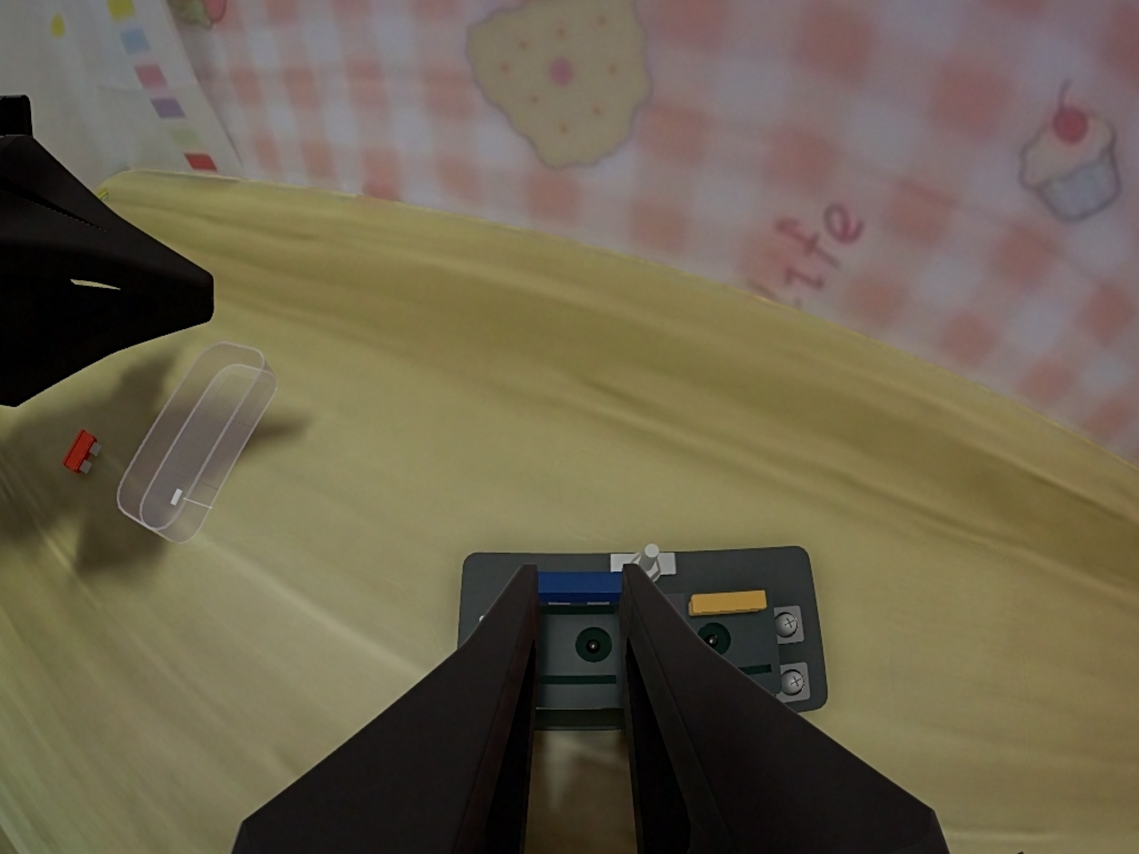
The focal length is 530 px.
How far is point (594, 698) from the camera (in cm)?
11.1
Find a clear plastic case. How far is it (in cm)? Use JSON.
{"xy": [190, 427], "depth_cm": 17.0}
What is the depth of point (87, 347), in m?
0.10
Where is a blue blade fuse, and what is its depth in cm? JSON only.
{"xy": [610, 591], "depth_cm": 10.2}
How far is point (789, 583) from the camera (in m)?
0.14
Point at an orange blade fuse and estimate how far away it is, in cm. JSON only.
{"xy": [739, 601], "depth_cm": 11.7}
